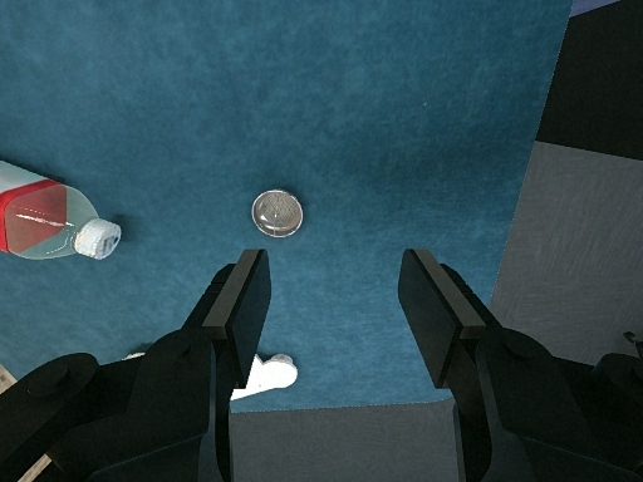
Determine whether the gripper is lined up with the silver disc at column 283, row 212 to a tolerance of 30 millimetres. Write 1 for yes and 0 for no. 0
How far must you still advance to be level with the silver disc at column 283, row 212? About 184 millimetres.
Along the approach direction, how far is the spot at pixel column 592, row 55 past the fingertips? About 277 millimetres.
Am I, at my fingertips, closer than 660 millimetres to the spot at pixel column 116, row 232? Write 1 for yes and 0 for no. 1
